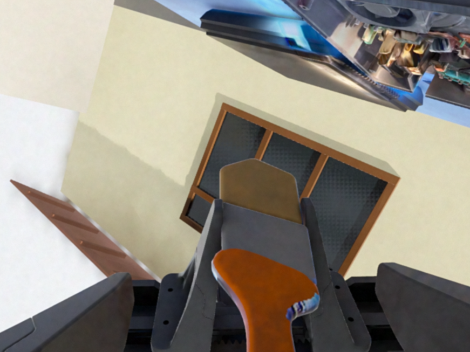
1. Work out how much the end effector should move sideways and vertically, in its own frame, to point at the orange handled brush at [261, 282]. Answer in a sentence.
To line the gripper up with the orange handled brush at [261, 282] in its own frame, it should move 0.6 cm to the right and 1.4 cm down.
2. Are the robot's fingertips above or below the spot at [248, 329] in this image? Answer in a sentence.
The robot's fingertips appear above the spot at [248, 329] in the image.
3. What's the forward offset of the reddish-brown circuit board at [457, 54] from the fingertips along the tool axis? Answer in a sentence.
To be level with the reddish-brown circuit board at [457, 54], the gripper must still advance 34.2 cm.
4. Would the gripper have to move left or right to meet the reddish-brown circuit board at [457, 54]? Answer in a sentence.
In this image, the reddish-brown circuit board at [457, 54] sits on the gripper's right.
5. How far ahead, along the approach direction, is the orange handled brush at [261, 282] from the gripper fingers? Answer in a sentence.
Only counting the approach direction, the orange handled brush at [261, 282] is forward of the fingertip plane by 2.7 cm.
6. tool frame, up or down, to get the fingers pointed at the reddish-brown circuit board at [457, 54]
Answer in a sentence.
In the gripper's frame, pointing straight at the reddish-brown circuit board at [457, 54] requires the gripper to move up.
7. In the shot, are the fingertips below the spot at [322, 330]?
No.
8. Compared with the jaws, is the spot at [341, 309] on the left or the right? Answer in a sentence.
To reach the spot at [341, 309], the hand has to go right.
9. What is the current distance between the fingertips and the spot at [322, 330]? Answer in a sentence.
From the fingertips, the distance to the spot at [322, 330] comes to 8.0 cm.
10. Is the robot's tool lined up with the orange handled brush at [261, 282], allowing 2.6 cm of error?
yes
